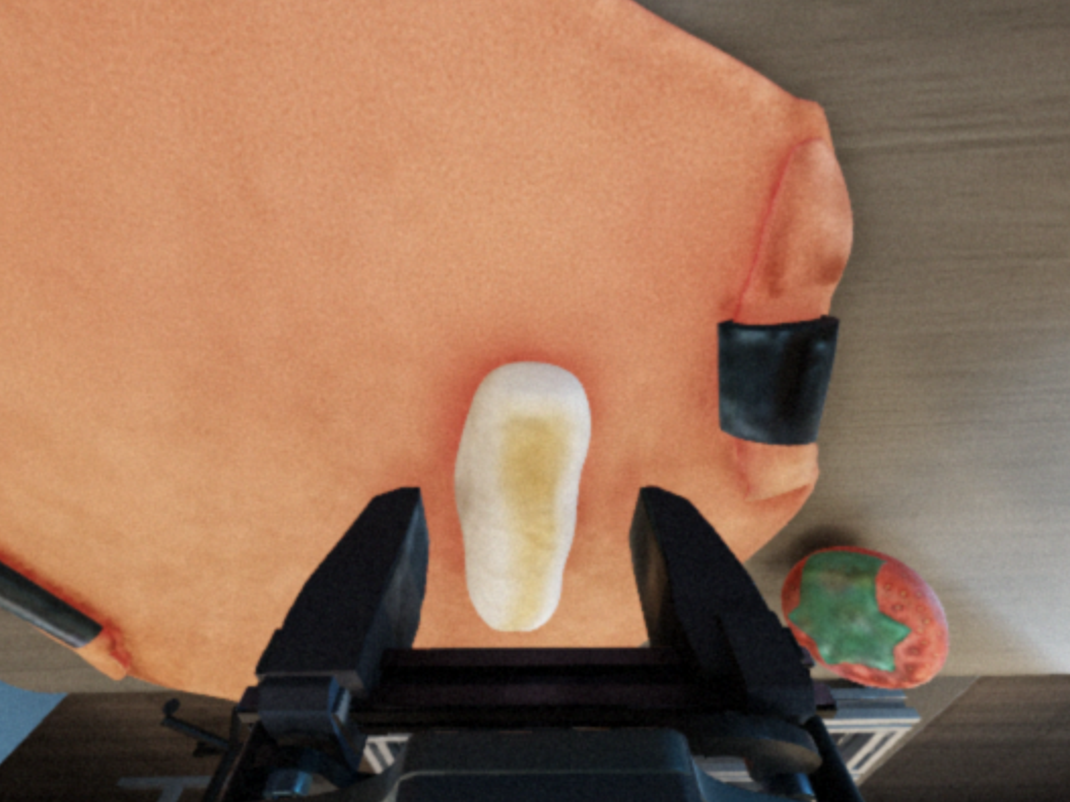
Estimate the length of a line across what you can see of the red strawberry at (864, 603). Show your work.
Real size ≈ 4.1 cm
Edges: (864, 548), (864, 686)
Apparent size = 686 − 548 = 138 px
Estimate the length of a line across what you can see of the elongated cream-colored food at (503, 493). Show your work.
Real size ≈ 3.2 cm
Edges: (454, 485), (576, 505)
Apparent size = √((576 − 454)² + (505 − 485)²) = 124 px
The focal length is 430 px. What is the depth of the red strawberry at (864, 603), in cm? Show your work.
Distance = focal length × real size ÷ apparent size = 430 × 4.1 ÷ 138 = 12.8 cm
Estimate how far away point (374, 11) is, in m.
0.072
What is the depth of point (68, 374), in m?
0.112
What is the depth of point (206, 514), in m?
0.141
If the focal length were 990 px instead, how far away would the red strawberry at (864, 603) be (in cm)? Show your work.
Distance = focal length × real size ÷ apparent size = 990 × 4.1 ÷ 138 = 29.4 cm
